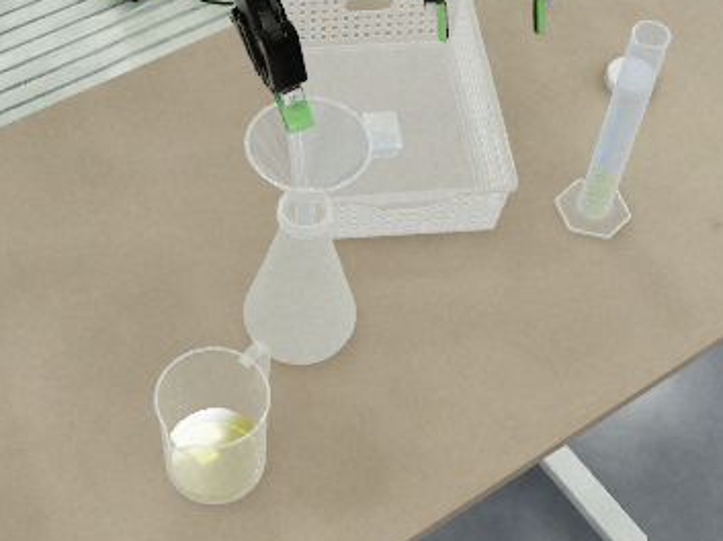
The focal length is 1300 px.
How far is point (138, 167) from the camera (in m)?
1.313
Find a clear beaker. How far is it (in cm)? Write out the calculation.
Pixel: (220, 390)
Opposite edges: (211, 346), (211, 504)
Size in pixels = 504 − 346 = 158 px
True size ≈ 13.5 cm
Distance = focal length × true size / size in pixels = 1300 × 13.5 / 158 = 111.1 cm
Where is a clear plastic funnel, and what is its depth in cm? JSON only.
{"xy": [336, 146], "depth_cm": 104.3}
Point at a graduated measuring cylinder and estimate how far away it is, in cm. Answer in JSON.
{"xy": [635, 80], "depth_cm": 113.4}
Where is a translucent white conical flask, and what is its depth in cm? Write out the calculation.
Pixel: (287, 318)
Opposite edges: (256, 278), (346, 278)
Size in pixels = 346 − 256 = 90 px
True size ≈ 7.9 cm
Distance = focal length × true size / size in pixels = 1300 × 7.9 / 90 = 114.1 cm
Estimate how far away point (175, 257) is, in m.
1.247
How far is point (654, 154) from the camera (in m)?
1.353
